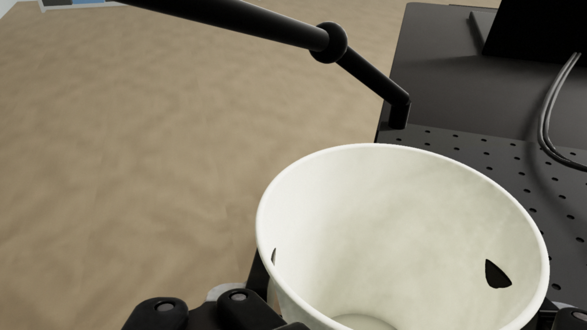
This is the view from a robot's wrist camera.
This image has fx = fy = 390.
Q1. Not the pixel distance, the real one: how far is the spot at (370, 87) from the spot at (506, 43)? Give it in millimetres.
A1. 401

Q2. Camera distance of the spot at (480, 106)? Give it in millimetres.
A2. 538

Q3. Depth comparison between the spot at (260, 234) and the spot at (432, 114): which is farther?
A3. spot at (432, 114)

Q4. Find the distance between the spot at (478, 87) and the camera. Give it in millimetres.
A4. 589

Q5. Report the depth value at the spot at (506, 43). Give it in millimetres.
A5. 674

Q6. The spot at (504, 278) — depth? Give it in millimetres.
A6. 135

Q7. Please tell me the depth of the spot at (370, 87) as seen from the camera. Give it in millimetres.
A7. 418

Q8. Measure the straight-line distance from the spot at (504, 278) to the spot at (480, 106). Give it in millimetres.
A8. 458

